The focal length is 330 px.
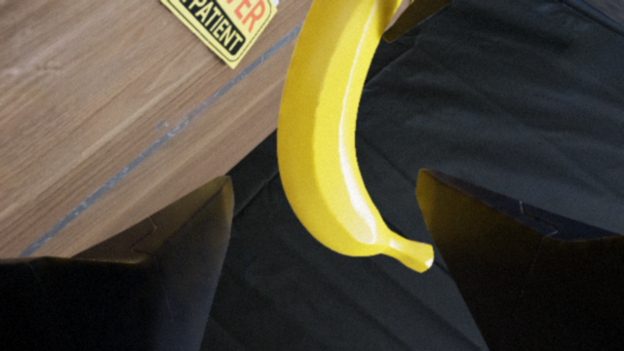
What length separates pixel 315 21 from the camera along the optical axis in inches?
5.23

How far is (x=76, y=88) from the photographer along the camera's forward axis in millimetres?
307

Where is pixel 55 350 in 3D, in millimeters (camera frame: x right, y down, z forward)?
(-32, 22, 41)

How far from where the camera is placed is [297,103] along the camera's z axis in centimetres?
13.4

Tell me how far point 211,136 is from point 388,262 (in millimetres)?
436

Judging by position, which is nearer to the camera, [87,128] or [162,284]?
[162,284]

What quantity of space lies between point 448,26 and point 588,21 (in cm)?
36.4

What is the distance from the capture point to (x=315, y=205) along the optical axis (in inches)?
5.58

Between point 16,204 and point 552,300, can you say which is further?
point 16,204

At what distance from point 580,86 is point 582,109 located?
2.59 inches

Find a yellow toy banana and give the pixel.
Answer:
[341,66]

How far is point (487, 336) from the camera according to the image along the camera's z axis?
0.268ft

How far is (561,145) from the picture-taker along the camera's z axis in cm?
76.3

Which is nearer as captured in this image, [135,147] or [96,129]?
[96,129]

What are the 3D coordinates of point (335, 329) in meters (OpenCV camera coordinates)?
(0.048, 0.306, 0.653)

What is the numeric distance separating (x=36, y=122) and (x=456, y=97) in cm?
79.7

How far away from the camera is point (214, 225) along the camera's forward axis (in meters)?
0.089

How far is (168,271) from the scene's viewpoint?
0.064m
